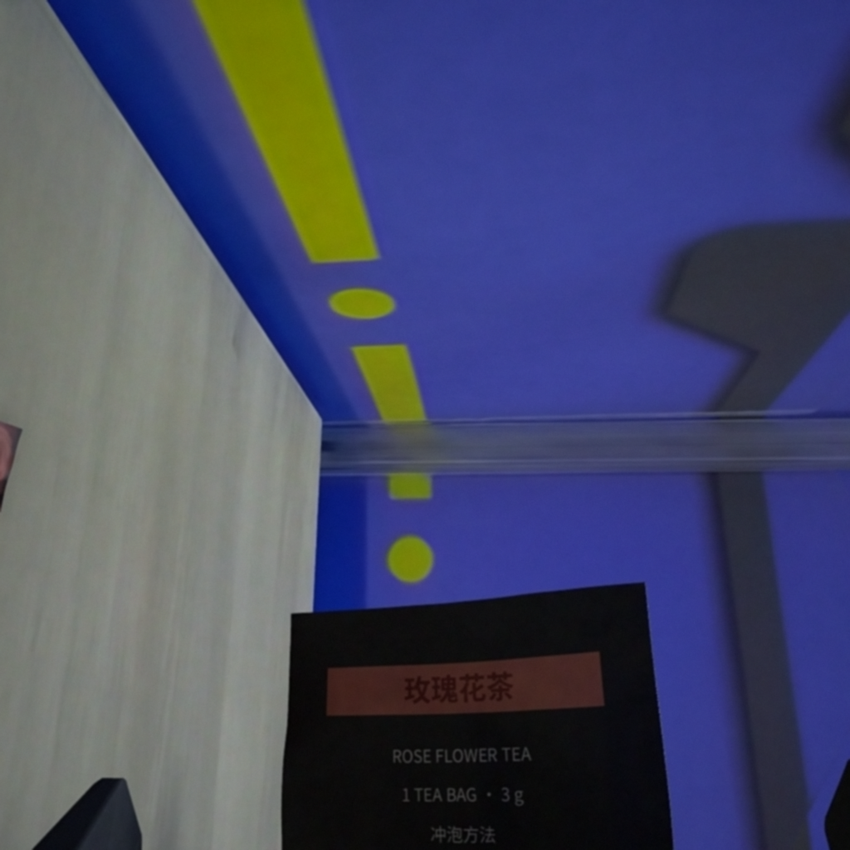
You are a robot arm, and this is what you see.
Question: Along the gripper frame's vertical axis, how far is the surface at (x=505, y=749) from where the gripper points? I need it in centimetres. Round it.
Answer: down 5 cm

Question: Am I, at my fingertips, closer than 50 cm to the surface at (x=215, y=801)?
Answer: yes

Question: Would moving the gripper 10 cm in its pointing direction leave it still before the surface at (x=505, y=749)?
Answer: no

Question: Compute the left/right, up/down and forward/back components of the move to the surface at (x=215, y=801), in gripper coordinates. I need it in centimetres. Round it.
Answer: left 10 cm, down 24 cm and forward 17 cm

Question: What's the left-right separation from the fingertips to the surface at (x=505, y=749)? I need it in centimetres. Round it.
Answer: right 1 cm

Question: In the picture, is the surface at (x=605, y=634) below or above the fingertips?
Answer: above

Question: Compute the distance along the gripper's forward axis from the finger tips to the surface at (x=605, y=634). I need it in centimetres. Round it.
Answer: around 6 cm

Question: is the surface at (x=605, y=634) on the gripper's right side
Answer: yes

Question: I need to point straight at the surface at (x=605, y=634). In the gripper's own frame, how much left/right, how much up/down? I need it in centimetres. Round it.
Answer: right 3 cm and down 3 cm

